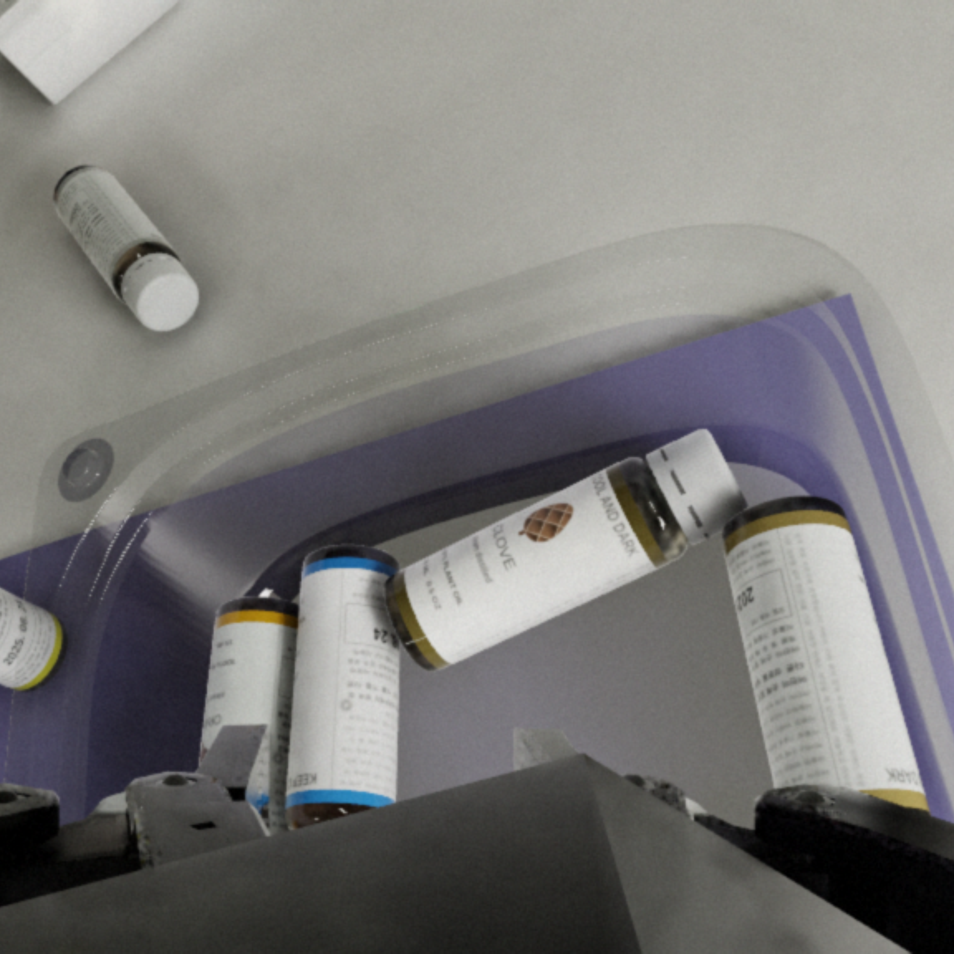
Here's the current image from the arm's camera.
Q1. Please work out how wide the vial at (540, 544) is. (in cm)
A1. 2.4 cm.

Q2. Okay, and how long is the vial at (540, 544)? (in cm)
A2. 6.3 cm.

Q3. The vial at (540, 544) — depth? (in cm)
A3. 23.5 cm.

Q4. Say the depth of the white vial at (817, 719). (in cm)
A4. 19.4 cm.

